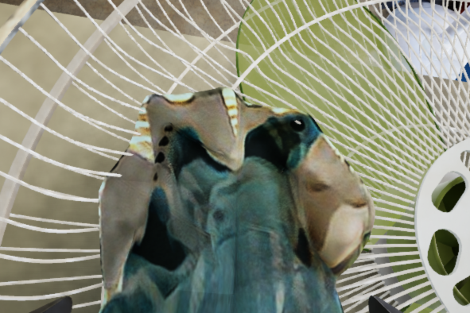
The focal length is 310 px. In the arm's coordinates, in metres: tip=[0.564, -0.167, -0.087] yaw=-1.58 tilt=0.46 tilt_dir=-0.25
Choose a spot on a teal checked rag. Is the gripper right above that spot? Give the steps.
Teal checked rag: at (184, 249)
Where the gripper would land: (221, 289)
Gap right in the image ≈ -0.014 m
Gap up in the image ≈ 0.013 m
Image right, in the arm's axes = (cos(yaw), sin(yaw)) = (cos(-1.58), sin(-1.58)) = (-0.009, -1.000)
Image up, in the arm's axes = (-sin(yaw), cos(yaw)) = (1.000, -0.009)
Move = gap right × image right + gap up × image up = -0.014 × (-0.009, -1.000) + 0.013 × (1.000, -0.009) = (0.013, 0.014) m
Target = tip + move = (0.564, -0.167) + (0.013, 0.014) = (0.577, -0.153) m
Length of the move = √(0.013² + 0.014²) = 0.019 m
Lined up (within 0.02 m)? 0.019 < 0.02, so yes
